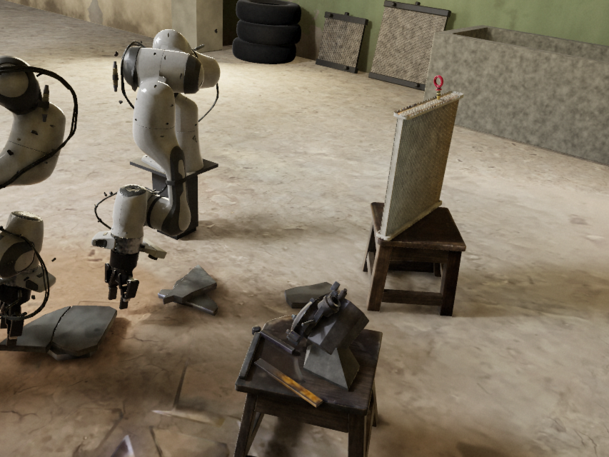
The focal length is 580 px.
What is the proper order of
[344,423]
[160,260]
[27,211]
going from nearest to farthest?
1. [344,423]
2. [160,260]
3. [27,211]

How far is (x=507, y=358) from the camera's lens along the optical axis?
1.672 meters

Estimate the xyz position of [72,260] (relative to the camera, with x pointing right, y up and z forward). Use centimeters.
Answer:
(-77.9, -10.9, 198.3)

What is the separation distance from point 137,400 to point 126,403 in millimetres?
27

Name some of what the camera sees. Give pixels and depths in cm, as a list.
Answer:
- long thin bar (278, 373): 114.5 cm
- small wooden stool (432, 248): 172.6 cm
- grey slab (91, 325): 162.1 cm

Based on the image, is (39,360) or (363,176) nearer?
(39,360)

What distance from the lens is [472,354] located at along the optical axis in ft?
5.499

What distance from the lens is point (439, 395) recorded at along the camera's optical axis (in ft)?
4.965

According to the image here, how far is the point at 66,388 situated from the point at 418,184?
1.126 m

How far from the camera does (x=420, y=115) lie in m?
1.628

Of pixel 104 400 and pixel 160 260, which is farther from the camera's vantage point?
pixel 160 260

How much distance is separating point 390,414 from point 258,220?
1.113 metres

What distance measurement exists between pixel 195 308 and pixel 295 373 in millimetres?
701

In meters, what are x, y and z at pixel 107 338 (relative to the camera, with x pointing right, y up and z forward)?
(-0.547, -0.305, 1.637)

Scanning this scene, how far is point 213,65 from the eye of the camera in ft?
6.228

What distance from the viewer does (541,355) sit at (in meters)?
1.691

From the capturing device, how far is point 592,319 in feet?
6.166

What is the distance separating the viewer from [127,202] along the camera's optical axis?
5.146ft
